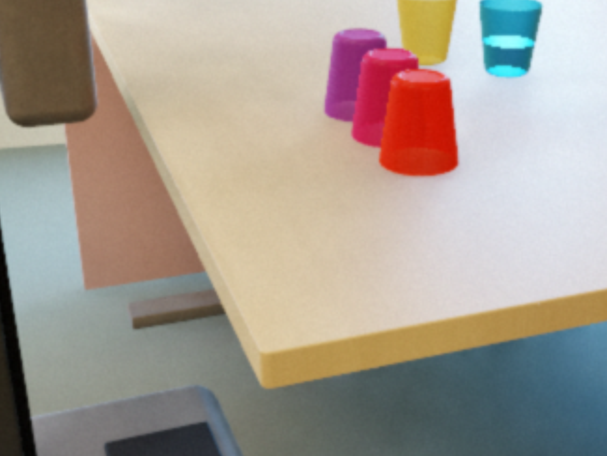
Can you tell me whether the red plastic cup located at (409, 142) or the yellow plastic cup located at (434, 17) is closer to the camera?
red plastic cup
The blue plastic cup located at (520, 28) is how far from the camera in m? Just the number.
1.23
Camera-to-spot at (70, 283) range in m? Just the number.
2.42
